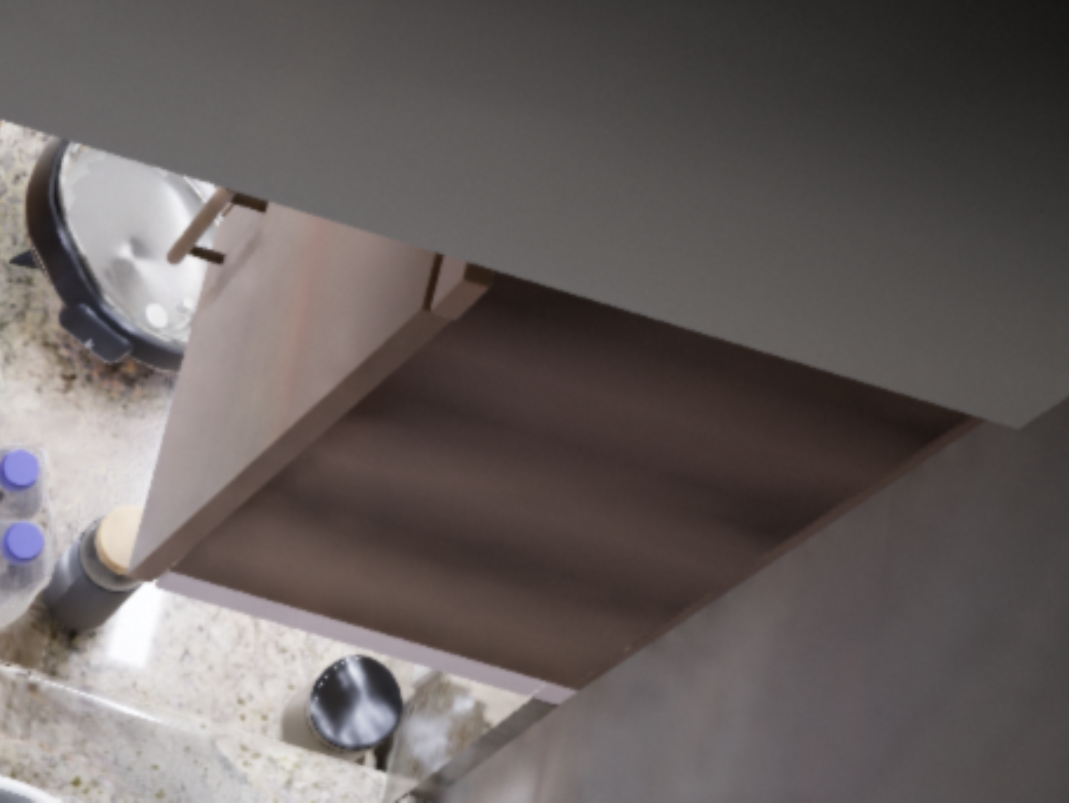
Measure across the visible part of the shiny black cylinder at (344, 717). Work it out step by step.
True span ≈ 7.0 cm
Edges: (313, 678), (370, 748)
Span in the image = √((370 − 313)² + (748 − 678)²) = 90 px
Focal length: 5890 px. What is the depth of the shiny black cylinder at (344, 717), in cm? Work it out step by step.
Distance from the camera = focal length × true span / span in the image = 5890 × 7.0 / 90 = 458.1 cm
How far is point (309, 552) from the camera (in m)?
3.91
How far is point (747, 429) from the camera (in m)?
3.38
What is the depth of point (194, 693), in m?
4.70
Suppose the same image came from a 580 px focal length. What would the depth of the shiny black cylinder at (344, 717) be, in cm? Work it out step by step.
Distance from the camera = focal length × true span / span in the image = 580 × 7.0 / 90 = 45.1 cm
